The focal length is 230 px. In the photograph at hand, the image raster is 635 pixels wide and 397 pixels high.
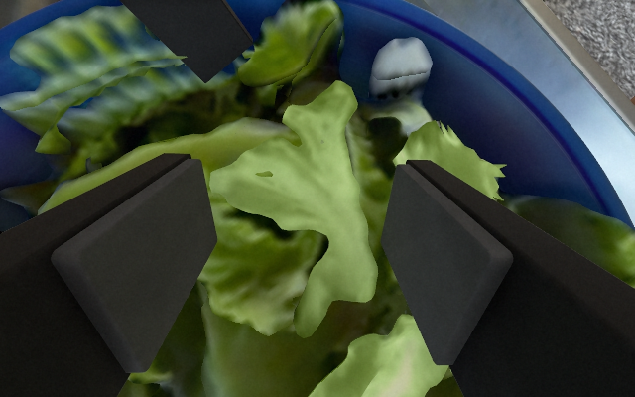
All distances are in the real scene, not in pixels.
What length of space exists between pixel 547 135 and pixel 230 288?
0.439 feet

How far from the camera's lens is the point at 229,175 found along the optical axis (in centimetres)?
7.4

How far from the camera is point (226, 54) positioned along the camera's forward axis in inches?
3.78

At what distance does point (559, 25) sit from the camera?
0.616ft

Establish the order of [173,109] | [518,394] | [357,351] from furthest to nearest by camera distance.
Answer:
1. [173,109]
2. [357,351]
3. [518,394]

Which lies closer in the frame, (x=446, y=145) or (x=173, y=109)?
(x=446, y=145)

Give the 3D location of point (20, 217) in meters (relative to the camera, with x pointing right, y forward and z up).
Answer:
(-0.145, 0.112, -0.009)

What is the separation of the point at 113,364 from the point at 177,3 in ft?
0.35

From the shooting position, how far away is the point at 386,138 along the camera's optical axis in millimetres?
93

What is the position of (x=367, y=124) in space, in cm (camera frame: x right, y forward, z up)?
(2.2, 10.1, 3.3)

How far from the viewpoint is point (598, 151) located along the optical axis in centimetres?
20.6

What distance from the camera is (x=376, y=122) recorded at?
0.10 metres

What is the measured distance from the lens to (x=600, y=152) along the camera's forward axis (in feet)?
0.67

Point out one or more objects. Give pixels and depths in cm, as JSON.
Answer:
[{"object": "green lettuce leaf", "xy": [300, 174], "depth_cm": 8.0}]

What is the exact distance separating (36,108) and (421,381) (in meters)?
0.18

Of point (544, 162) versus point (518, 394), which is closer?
point (518, 394)

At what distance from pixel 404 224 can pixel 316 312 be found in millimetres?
35

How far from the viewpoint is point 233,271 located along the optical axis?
7.5 centimetres
